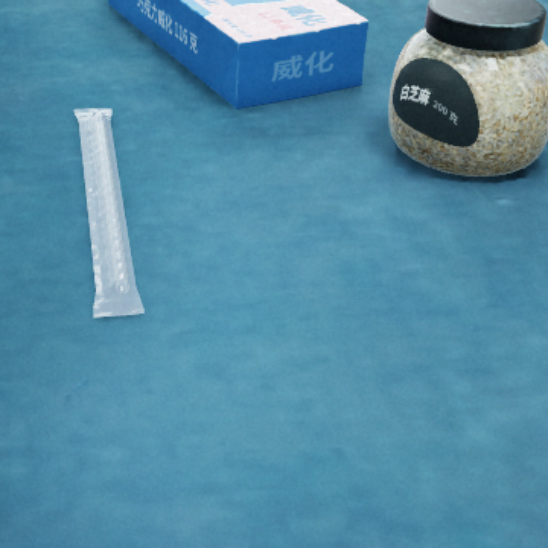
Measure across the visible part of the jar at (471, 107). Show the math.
True size ≈ 7.1 cm
Edges: (465, 174), (478, 50)
Size in the image = √((478 − 465)² + (174 − 50)²) = 125 px
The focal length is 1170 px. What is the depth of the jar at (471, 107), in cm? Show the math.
Distance = focal length × true size / size in the image = 1170 × 7.1 / 125 = 66.5 cm
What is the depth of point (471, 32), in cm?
63.8
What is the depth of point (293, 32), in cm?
74.1
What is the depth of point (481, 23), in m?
0.637
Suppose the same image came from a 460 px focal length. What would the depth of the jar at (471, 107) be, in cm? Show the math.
Distance = focal length × true size / size in the image = 460 × 7.1 / 125 = 26.1 cm
